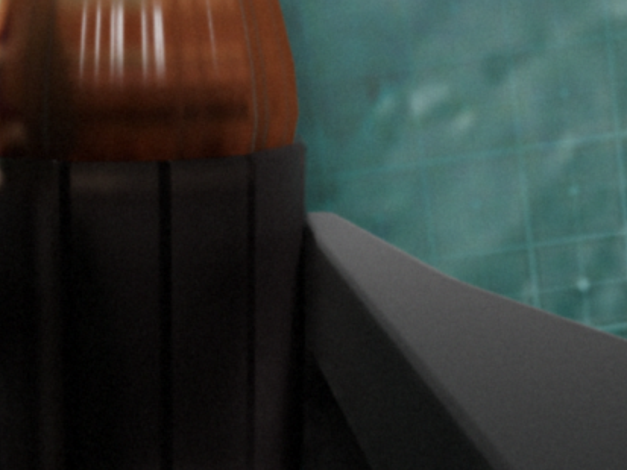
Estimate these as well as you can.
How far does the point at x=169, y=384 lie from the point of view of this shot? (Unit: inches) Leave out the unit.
3.9

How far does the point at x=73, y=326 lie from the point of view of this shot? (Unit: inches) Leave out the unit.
3.8

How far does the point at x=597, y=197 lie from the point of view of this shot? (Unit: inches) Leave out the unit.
5.2

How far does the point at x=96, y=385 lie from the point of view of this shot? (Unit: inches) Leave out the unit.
3.9

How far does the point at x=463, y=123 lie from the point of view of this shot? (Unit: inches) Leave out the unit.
5.2

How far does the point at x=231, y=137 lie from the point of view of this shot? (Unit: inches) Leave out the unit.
3.9

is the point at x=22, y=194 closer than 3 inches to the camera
no

